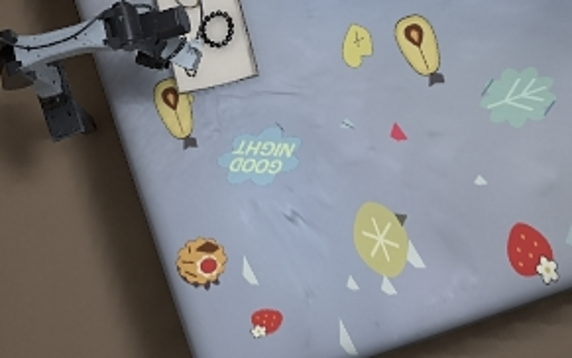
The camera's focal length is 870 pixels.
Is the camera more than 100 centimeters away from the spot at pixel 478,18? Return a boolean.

True

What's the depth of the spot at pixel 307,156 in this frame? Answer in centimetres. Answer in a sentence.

Relative to the camera, the spot at pixel 307,156 sits at a depth of 204 centimeters.

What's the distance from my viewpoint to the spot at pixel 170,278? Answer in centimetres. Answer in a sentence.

From where the picture was taken, the spot at pixel 170,278 is about 203 centimeters away.

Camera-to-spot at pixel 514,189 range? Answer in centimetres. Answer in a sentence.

In camera coordinates, the spot at pixel 514,189 has a depth of 207 centimeters.

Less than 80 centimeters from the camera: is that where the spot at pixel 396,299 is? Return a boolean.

False

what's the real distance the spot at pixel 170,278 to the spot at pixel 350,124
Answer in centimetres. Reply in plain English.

Straight-line distance, the spot at pixel 170,278 to the spot at pixel 350,124: 55 centimeters.

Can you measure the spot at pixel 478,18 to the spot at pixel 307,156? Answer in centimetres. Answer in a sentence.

Measured point to point, the spot at pixel 478,18 and the spot at pixel 307,156 are 52 centimeters apart.

